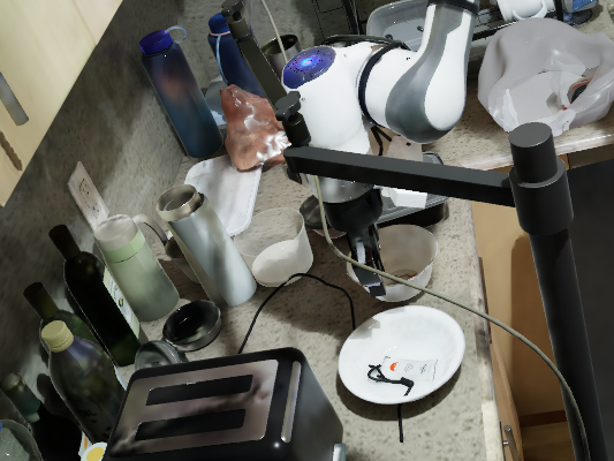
In camera coordinates, the pale green container @ (112, 242) has a depth of 1.44 meters.
The camera depth at the cylindrical drink container @ (227, 285) is 1.46 meters.
The distance between the lens and the white plastic bag @ (518, 70) is 1.61 meters.
